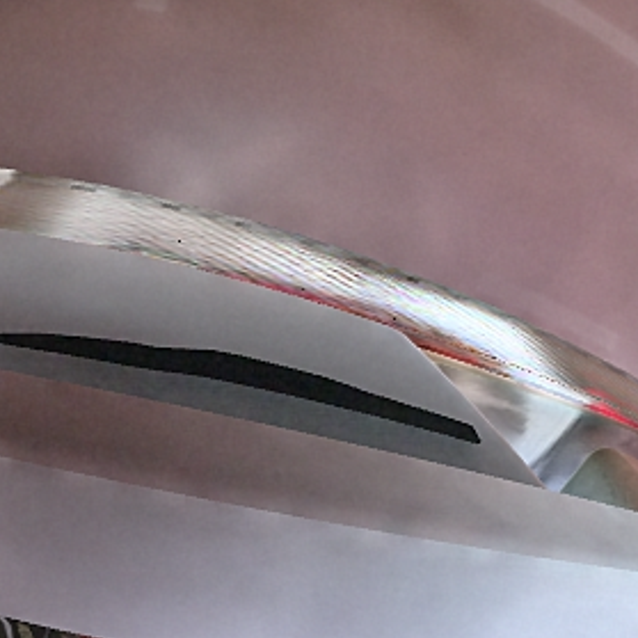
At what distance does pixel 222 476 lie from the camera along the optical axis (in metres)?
0.026

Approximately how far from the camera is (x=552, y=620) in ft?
0.111

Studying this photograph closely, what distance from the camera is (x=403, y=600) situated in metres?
0.030

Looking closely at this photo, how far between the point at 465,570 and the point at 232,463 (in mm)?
16

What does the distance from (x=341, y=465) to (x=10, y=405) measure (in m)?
0.020

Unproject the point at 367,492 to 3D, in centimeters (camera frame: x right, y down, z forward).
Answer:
(0.3, 1.0, 3.0)

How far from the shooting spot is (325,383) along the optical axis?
0.245 feet

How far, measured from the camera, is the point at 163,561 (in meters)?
0.026

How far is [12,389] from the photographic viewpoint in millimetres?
27

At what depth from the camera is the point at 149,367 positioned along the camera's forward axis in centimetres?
6.9

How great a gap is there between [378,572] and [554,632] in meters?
0.020

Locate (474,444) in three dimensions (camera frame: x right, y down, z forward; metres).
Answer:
(0.026, 0.019, 0.084)

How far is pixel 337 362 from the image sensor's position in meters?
0.097

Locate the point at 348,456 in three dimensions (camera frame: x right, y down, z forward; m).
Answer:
(0.002, 0.008, 0.033)

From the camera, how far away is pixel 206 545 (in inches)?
1.02

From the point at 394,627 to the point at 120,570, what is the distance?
0.062 ft
